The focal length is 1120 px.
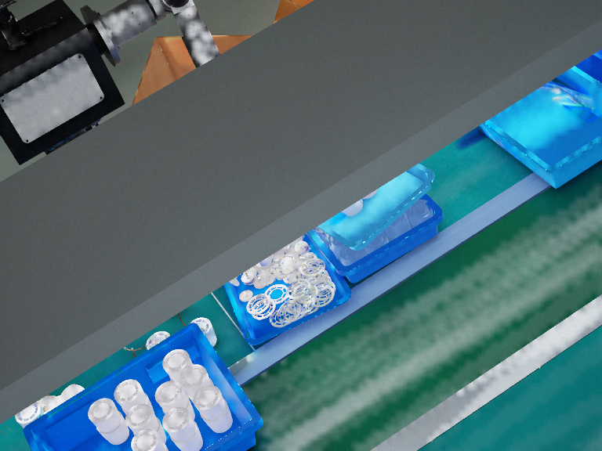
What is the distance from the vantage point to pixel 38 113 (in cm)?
255.4

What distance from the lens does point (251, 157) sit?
1.24m

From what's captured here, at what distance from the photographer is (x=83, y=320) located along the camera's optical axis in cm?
113.2

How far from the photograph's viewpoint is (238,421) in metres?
2.33

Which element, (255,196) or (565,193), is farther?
(565,193)

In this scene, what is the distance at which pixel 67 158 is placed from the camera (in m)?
1.33

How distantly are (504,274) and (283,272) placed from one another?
19.83 inches

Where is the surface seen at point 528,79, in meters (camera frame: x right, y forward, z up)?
(0.250, 1.227, 0.160)

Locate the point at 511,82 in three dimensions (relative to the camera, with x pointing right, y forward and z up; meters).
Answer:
(0.229, 1.216, 0.156)

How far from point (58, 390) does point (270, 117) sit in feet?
4.75

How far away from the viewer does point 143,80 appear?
3.88 m

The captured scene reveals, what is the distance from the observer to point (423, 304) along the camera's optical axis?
2.41 m

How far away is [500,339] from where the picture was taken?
7.529 ft

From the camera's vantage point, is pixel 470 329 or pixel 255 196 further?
pixel 470 329

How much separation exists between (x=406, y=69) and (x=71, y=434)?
140.5cm

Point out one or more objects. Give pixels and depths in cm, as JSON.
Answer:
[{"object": "blue tray", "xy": [362, 267], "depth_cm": 244.7}, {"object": "white housings", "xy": [176, 402], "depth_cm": 228.4}]

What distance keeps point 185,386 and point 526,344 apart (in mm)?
701
